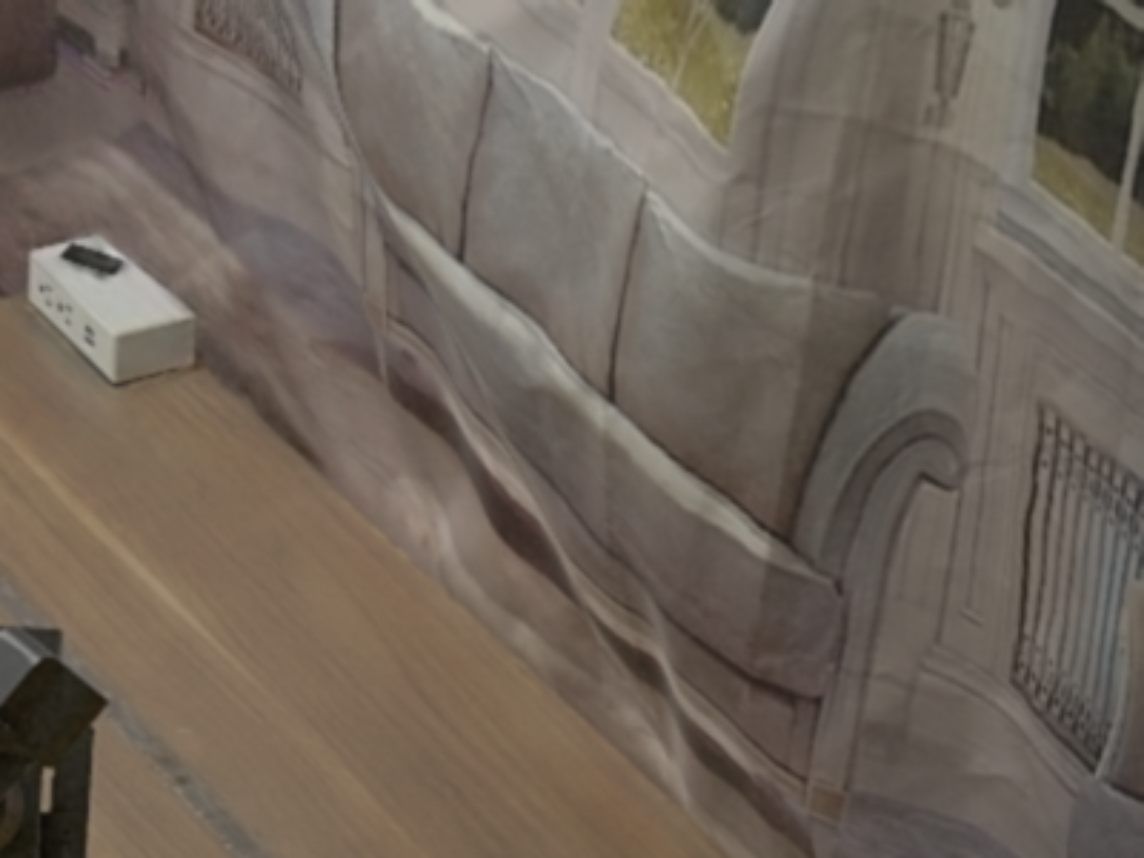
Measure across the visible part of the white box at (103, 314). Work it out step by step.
Physical size ≈ 7.9 cm
Edges: (74, 346), (144, 272)
Size in the image = √((144 − 74)² + (346 − 272)²) = 102 px
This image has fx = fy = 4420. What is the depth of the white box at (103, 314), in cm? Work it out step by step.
Depth = focal length × physical size ÷ size in the image = 4420 × 7.9 ÷ 102 = 342.3 cm
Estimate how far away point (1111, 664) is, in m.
2.442
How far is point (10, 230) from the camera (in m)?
3.481
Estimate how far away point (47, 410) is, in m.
3.256
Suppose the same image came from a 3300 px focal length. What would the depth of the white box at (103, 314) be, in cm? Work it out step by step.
Depth = focal length × physical size ÷ size in the image = 3300 × 7.9 ÷ 102 = 255.6 cm
